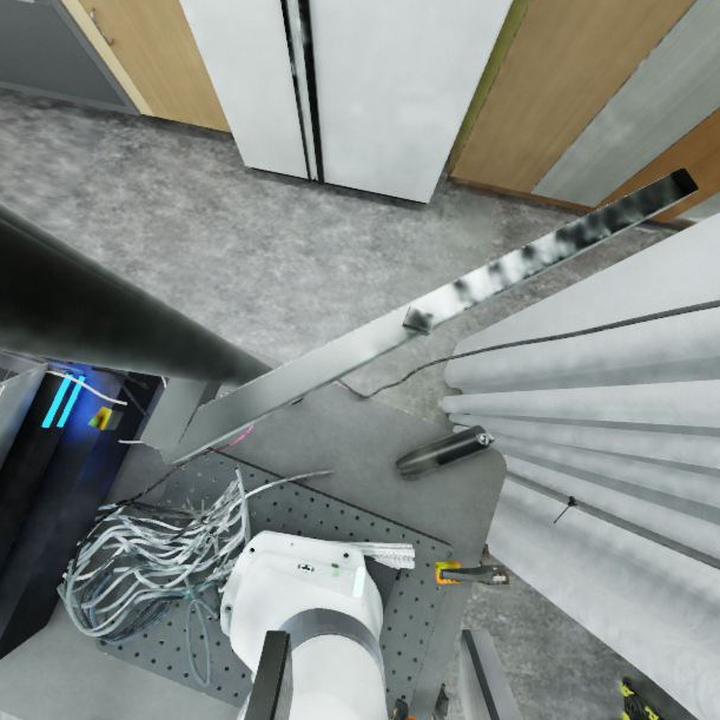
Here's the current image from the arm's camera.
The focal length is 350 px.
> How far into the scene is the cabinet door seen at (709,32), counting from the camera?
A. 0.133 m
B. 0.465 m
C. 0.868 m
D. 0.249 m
C
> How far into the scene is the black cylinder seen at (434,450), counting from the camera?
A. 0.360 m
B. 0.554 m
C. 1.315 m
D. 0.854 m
B
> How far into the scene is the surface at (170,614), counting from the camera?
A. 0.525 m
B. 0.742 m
A
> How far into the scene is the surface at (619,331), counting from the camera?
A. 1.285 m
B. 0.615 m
B
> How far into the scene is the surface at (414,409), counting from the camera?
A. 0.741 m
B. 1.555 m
B
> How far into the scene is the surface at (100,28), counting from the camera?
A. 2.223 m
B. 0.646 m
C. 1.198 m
C
